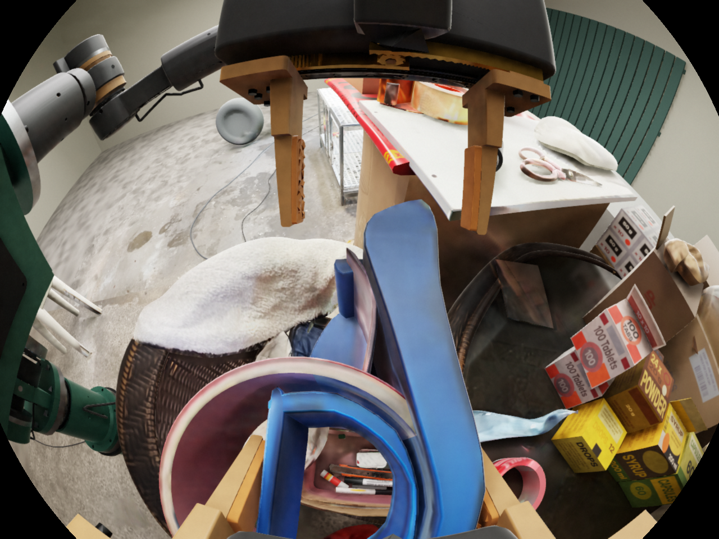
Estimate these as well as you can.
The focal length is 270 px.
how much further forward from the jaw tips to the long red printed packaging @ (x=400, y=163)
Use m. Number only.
0.242
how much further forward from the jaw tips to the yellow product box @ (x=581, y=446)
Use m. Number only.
0.138
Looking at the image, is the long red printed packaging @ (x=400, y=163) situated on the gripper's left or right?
right
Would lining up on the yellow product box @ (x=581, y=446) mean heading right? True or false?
true
